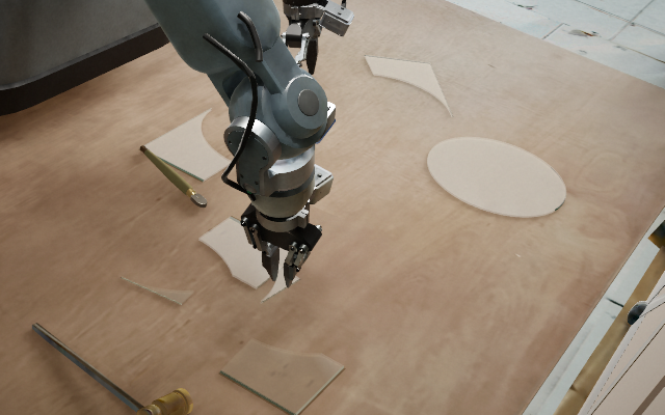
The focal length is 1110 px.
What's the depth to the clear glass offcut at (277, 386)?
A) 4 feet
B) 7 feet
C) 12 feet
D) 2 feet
A

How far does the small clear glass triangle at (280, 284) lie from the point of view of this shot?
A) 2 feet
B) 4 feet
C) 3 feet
B

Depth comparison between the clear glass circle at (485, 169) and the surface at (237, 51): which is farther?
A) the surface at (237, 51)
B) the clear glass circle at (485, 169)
B

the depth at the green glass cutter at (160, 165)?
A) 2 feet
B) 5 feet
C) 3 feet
B

